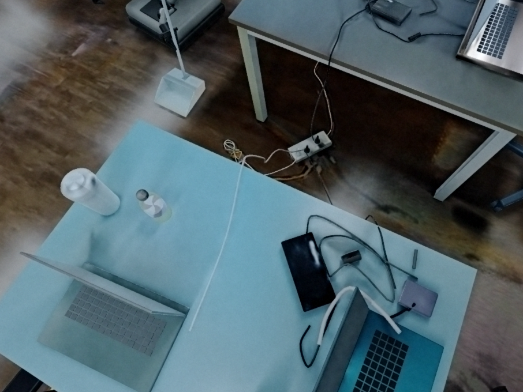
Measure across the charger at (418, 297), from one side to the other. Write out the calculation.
Actual size ~ 7.5 cm
Edge pixels: (412, 310), (424, 286)
Apparent size = sqrt((424 - 412)**2 + (310 - 286)**2) = 27 px
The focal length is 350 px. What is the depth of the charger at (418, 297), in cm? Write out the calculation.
Distance from the camera = focal length * actual size / apparent size = 350 * 7.5 / 27 = 97.2 cm
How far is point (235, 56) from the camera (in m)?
2.38
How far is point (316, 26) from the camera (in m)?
1.43
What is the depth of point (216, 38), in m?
2.45
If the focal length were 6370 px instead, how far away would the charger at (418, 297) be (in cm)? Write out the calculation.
Distance from the camera = focal length * actual size / apparent size = 6370 * 7.5 / 27 = 1769.4 cm
